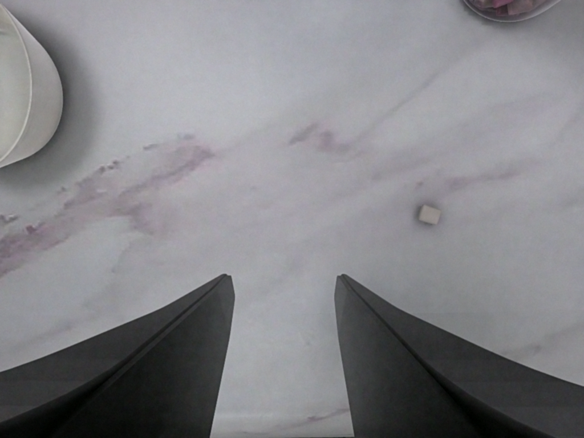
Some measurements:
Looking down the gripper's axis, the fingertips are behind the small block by 12.1 centimeters.
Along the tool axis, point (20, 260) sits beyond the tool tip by 11.0 centimeters.
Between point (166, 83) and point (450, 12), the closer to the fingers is point (166, 83).
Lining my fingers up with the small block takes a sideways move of 10.2 centimeters to the right.
